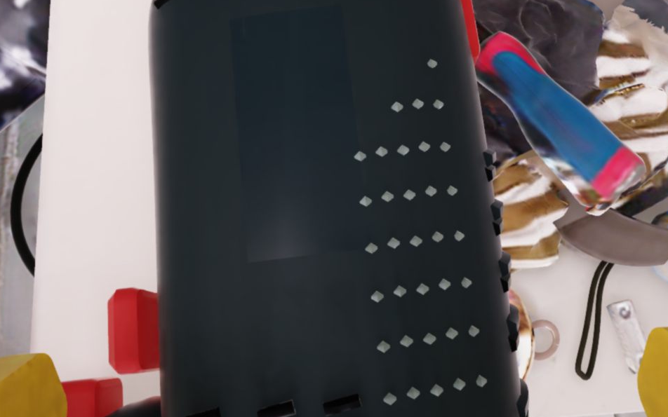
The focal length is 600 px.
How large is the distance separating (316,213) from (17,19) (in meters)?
0.216

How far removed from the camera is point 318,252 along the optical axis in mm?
104

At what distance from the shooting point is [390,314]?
10.2 centimetres

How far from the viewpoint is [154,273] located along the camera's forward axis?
155mm

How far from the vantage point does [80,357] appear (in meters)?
0.148

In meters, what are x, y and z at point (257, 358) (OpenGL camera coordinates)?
(-0.013, -0.026, -0.102)

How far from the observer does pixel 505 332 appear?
11.0 centimetres

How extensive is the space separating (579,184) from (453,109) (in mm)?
258

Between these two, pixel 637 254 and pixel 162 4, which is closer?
pixel 162 4

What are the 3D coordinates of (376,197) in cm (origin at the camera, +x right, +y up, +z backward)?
(0.8, 0.2, -10.7)

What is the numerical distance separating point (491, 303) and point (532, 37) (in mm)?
338

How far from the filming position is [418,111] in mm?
112

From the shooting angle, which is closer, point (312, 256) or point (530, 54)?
point (312, 256)

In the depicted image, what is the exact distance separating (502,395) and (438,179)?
1.57 inches

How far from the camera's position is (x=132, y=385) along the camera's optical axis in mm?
148

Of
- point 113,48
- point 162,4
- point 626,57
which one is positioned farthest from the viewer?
point 626,57

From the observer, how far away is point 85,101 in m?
0.165
